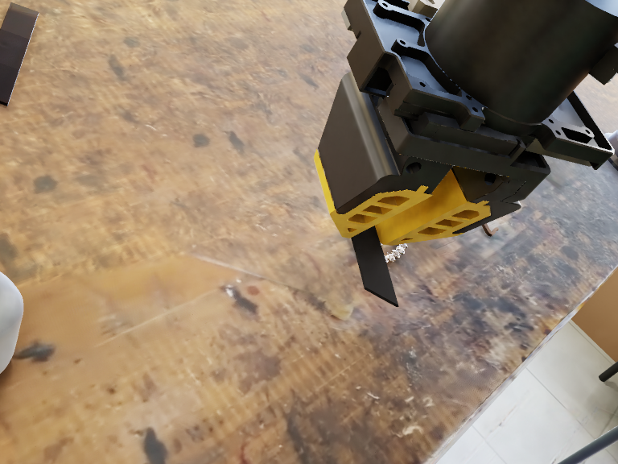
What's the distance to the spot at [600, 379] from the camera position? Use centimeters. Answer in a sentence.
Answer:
The z-distance from the camera to the spot at [600, 379] is 183.5cm.
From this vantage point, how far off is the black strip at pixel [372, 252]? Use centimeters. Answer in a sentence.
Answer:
In camera coordinates, the black strip at pixel [372, 252] has a depth of 30.5cm.
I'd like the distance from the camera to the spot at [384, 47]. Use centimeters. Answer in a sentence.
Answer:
The estimated depth of the spot at [384, 47] from the camera is 22.2cm.
